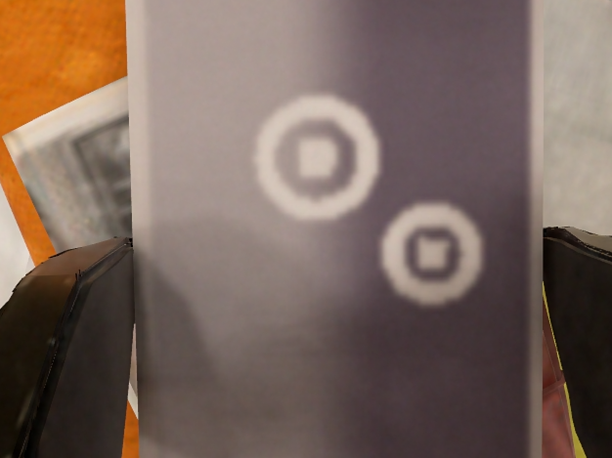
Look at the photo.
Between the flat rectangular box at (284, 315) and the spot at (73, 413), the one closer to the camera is the spot at (73, 413).
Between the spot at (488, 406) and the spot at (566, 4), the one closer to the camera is the spot at (488, 406).
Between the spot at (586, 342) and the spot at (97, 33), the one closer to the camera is the spot at (586, 342).
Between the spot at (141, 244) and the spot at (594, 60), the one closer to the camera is the spot at (141, 244).
